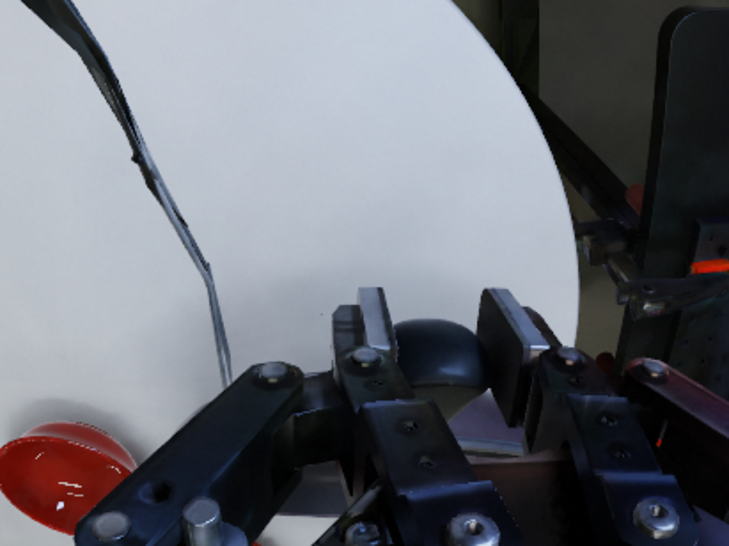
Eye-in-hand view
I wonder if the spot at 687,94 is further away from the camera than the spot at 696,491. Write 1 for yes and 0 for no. 1
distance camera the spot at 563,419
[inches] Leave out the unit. 4.2
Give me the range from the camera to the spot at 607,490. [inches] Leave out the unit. 3.1
